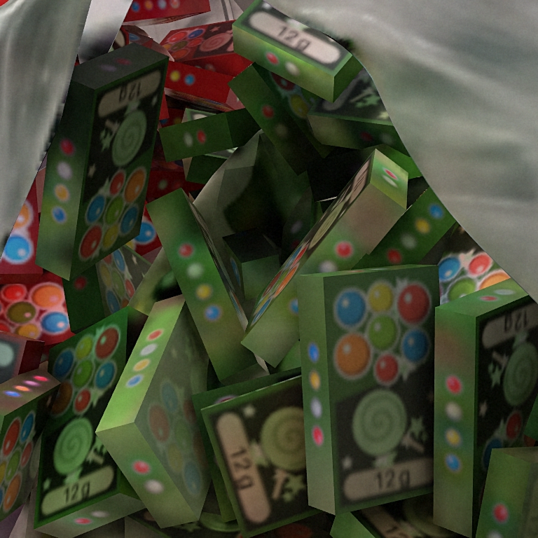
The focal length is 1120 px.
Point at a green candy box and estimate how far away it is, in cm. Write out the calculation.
Position in the image: (87, 156)
Opposite edges: (80, 273), (118, 48)
Apparent size = √((118 - 80)² + (273 - 48)²) = 228 px
Actual size ≈ 8.2 cm
Depth = focal length · actual size / apparent size = 1120 · 8.2 / 228 = 40.3 cm
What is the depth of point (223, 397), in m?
0.403
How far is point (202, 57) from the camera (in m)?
0.685
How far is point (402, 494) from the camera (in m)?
0.368
